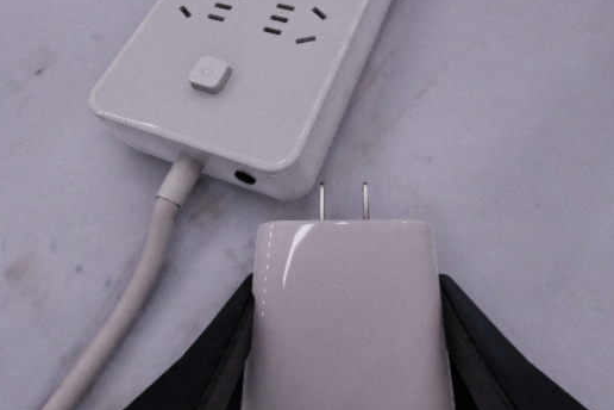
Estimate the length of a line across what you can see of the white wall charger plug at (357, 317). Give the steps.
True span ≈ 4.3 cm
Edges: (253, 317), (442, 317)
Span in pixels = 442 - 253 = 189 px
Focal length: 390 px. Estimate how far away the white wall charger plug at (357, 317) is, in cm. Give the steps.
Depth = focal length × true span / span in pixels = 390 × 4.3 / 189 = 8.9 cm
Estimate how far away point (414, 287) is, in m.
0.09
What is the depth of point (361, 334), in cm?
8.6
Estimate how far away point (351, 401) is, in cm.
8.0
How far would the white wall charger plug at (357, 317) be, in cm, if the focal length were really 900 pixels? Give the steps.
Depth = focal length × true span / span in pixels = 900 × 4.3 / 189 = 20.5 cm
